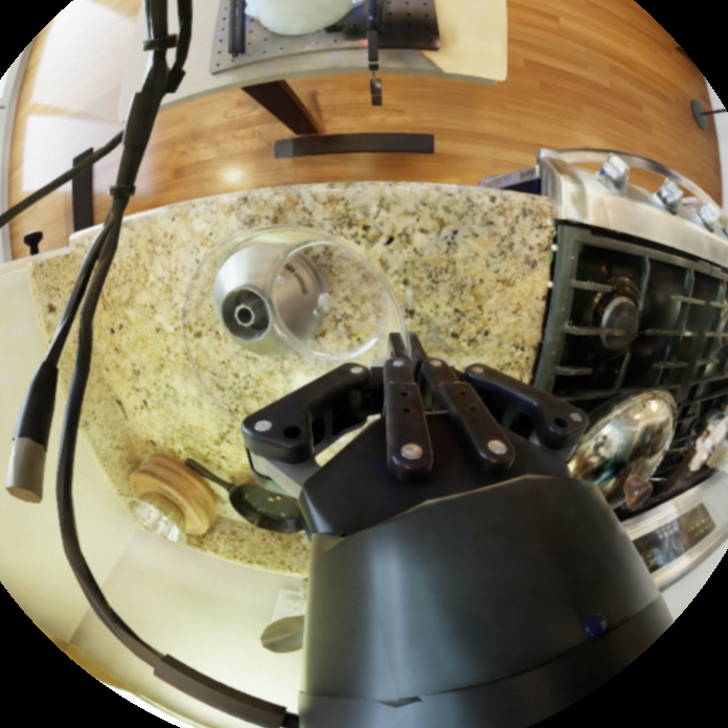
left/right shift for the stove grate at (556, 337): right: 22.9 centimetres
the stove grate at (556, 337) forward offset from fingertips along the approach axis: 13.5 centimetres
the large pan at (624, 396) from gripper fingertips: 36.0 centimetres
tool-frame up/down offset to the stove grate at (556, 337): down: 5.5 centimetres
